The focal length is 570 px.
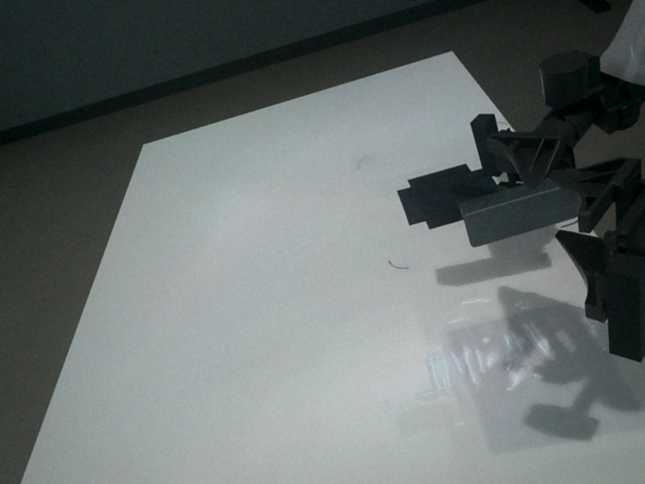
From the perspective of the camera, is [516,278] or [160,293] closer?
[516,278]

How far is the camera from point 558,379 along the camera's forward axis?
606 millimetres

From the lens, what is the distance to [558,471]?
53.3cm

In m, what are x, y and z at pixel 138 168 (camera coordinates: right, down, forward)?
(-0.425, -0.170, 1.311)

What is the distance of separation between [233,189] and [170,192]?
0.155m

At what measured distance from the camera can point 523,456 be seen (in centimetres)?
55.3

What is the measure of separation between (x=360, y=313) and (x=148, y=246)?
470mm

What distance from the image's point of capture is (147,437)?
0.700 metres

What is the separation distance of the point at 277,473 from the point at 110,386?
30.3 cm

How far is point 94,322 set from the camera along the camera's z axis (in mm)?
908

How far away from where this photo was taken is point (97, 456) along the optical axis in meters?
0.698

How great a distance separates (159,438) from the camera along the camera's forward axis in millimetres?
694

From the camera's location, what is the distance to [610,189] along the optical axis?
1.641 feet

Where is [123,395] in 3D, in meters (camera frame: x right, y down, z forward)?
(-0.269, 0.207, 0.766)

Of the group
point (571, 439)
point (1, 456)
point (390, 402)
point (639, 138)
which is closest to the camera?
point (571, 439)

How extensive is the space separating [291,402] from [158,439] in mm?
170

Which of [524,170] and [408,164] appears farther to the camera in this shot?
[408,164]
